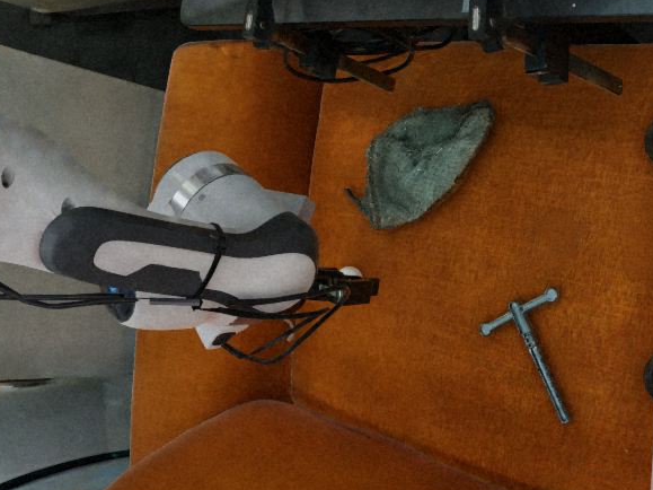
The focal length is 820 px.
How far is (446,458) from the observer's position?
1053mm

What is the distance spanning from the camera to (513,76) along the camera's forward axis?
1033mm

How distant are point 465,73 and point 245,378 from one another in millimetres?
527

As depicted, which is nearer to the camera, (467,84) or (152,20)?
(467,84)

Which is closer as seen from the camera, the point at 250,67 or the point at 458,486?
the point at 458,486

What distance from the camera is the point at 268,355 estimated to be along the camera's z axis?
1.22m

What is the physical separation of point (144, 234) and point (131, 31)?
1.83 metres

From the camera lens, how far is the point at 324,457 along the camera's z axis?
1016mm

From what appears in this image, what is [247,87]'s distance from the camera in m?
1.17

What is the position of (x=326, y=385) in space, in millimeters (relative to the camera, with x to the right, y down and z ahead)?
(0, 203, 1185)

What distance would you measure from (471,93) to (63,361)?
0.71 metres

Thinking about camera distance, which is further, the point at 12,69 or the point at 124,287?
the point at 12,69

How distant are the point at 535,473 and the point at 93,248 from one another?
2.043ft

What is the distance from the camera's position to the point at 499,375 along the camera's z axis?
1000mm

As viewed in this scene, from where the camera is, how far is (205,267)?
25.83 inches

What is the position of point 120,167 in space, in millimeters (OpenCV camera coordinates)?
(-319, -119, 1273)

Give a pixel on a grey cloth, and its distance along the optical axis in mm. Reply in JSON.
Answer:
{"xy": [423, 168], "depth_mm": 1050}

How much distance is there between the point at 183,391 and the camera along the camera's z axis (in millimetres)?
1184
